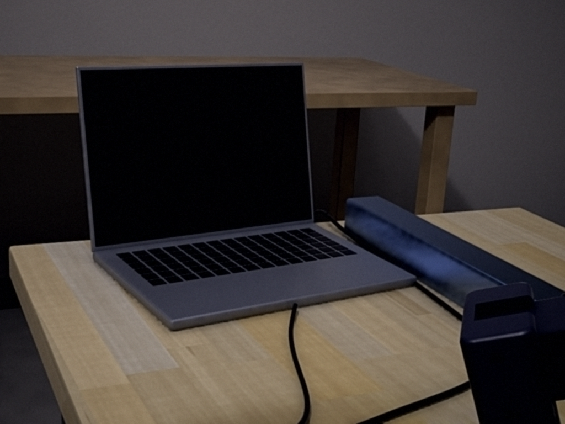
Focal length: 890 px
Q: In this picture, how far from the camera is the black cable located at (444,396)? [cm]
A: 74.8 cm
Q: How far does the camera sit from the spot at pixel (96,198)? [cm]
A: 101.2 cm
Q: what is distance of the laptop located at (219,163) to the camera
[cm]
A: 109.2 cm
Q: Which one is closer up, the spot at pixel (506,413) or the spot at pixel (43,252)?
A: the spot at pixel (506,413)
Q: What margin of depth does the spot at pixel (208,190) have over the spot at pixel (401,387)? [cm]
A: 31.7 cm
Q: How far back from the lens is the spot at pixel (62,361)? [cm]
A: 77.6 cm
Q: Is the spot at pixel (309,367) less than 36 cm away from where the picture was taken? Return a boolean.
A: false
